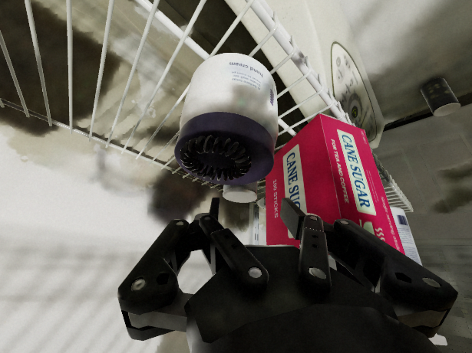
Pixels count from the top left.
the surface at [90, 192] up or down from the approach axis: down
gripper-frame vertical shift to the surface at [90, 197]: down: 4.6 cm
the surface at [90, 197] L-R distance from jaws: left: 25.2 cm
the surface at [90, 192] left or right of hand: left
